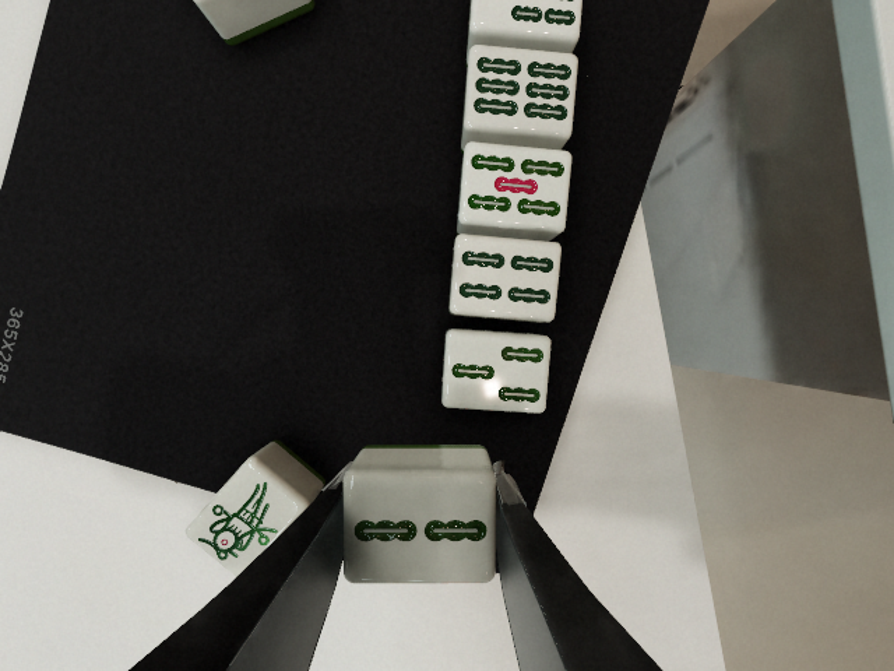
How wide does the hand have to open to take the white mahjong tile located at x=440, y=531?
A) 1.4 centimeters
B) 2.4 centimeters
C) 4.3 centimeters

C)

